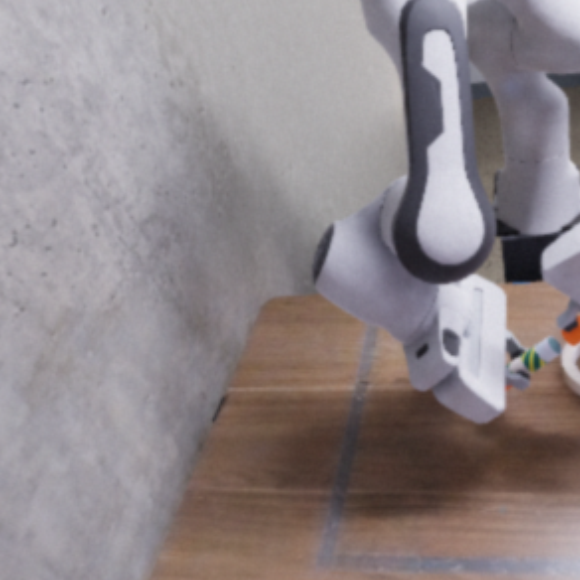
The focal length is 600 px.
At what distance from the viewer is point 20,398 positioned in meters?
0.648

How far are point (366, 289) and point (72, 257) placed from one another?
1.083ft

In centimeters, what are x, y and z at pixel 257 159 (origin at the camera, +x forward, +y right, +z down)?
(116.5, -4.6, -24.1)

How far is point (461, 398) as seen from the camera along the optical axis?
2.027 ft

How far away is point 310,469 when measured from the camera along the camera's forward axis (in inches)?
32.24

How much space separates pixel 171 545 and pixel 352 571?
9.84 inches

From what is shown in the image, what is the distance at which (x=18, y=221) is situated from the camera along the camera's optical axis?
663mm

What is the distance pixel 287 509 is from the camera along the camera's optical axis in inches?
30.94

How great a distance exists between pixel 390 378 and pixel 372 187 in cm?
113.4

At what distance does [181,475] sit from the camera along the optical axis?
0.878m

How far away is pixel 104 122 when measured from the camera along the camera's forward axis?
789 mm

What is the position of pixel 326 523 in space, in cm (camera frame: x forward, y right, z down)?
(75.0, 5.3, 29.5)

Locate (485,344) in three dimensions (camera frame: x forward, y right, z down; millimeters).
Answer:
(665, 231, 64)

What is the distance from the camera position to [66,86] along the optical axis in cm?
73.7

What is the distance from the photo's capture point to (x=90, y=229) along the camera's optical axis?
0.753m

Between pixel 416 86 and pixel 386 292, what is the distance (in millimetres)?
209
